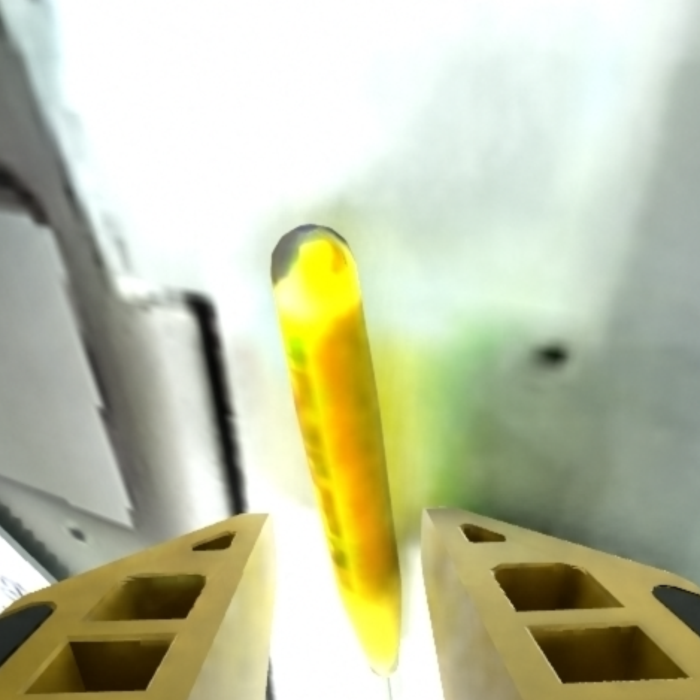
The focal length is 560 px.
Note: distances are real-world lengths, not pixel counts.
The distance separating pixel (379, 542) and pixel (142, 667) is roughly 4 centimeters.
The range from the camera to the yellow tapered stick at (354, 467) is 8 centimeters.
In this image, the depth of pixel (379, 542) is roughly 9 centimeters.
